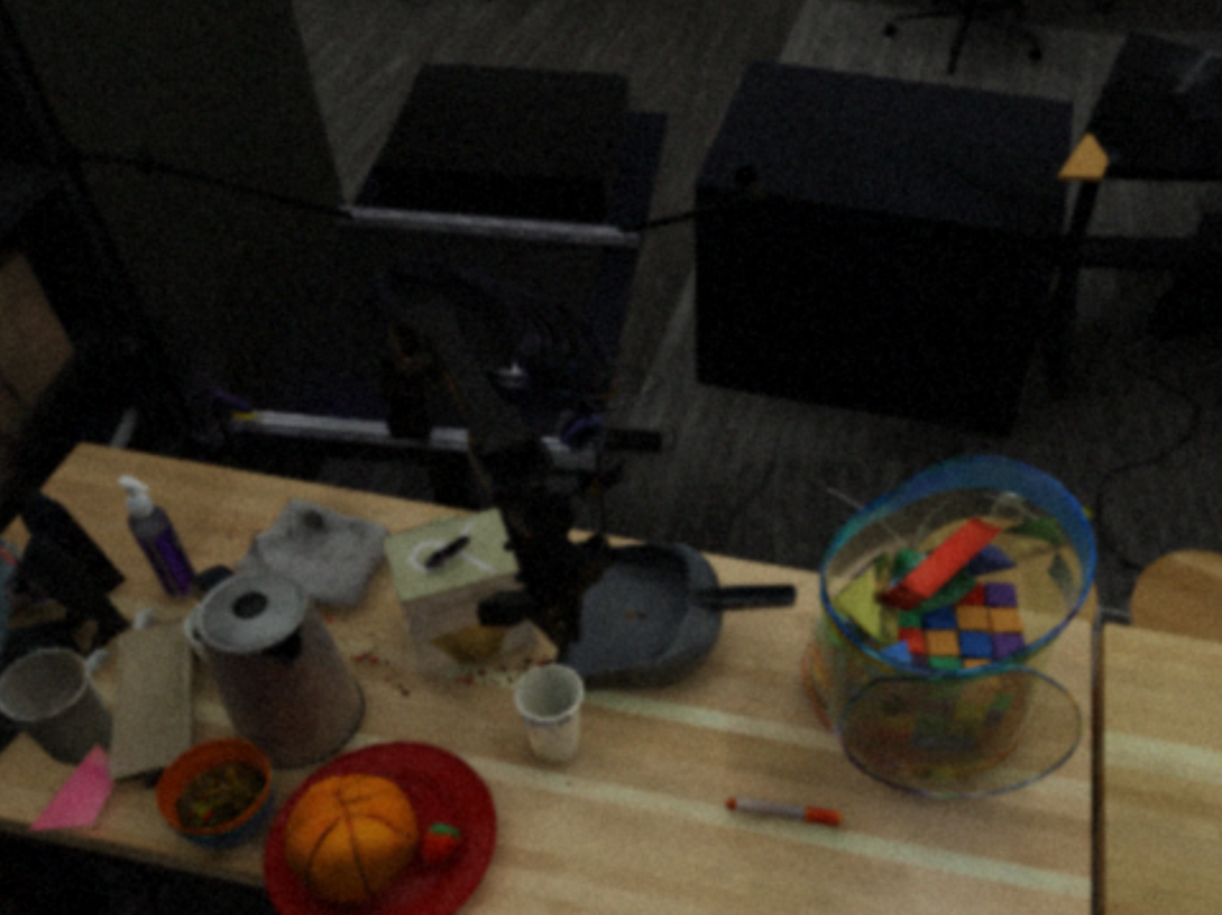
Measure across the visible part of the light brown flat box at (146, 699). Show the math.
Real size ≈ 9.3 cm
Edge pixels: (115, 697), (191, 703)
Size in pixels = √((191 − 115)² + (703 − 697)²) = 76 px
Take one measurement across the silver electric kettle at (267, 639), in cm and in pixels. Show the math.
Real size ≈ 25.1 cm
Edge pixels: (240, 572), (318, 761)
Size in pixels = √((318 − 240)² + (761 − 572)²) = 204 px
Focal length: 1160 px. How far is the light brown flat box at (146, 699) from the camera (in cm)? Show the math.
Distance from the camera = focal length × real size / size in pixels = 1160 × 9.3 / 76 = 141.9 cm
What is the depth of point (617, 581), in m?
1.61
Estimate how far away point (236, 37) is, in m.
2.41
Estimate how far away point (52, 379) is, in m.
2.18
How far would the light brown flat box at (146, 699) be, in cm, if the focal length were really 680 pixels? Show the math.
Distance from the camera = focal length × real size / size in pixels = 680 × 9.3 / 76 = 83.2 cm
